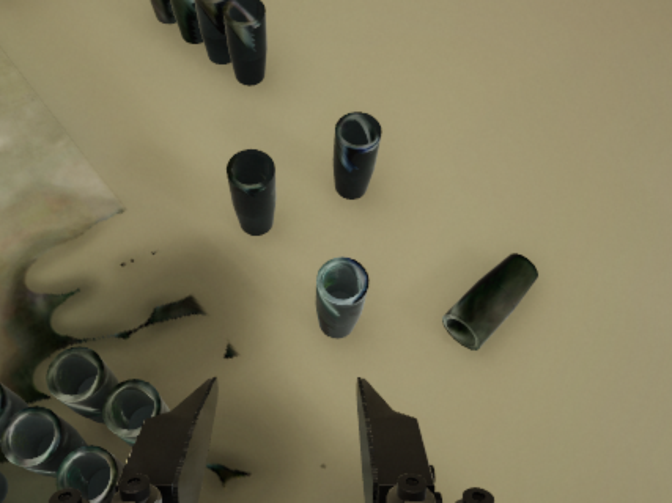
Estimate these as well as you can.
Can you tell if pixel [167, 473] is closer to the camera than pixel [210, 407]?
Yes

I'm wondering how far pixel [210, 407] is from pixel [361, 286]. Report lengths in centimetres.
13.5 cm

Pixel [63, 385] and pixel [48, 431]: distance in centimetres?
2.4 cm

